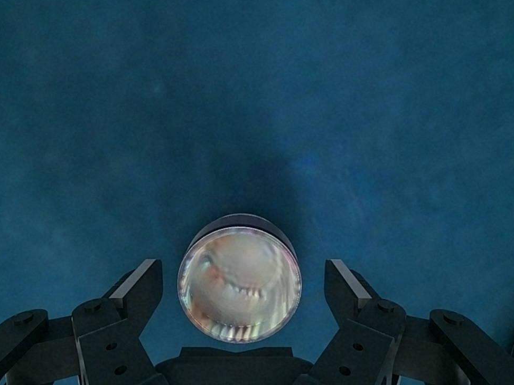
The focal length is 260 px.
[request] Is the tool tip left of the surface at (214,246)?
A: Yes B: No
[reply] B
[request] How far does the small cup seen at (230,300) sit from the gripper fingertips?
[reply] 2.9cm
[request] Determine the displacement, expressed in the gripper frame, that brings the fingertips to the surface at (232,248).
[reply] 0.7cm left; 0.6cm up; 1.8cm forward
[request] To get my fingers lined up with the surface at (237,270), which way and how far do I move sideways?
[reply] 0.4cm left
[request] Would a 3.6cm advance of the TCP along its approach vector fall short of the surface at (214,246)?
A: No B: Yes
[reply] A
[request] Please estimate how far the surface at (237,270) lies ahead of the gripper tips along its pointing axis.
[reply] 1.8cm
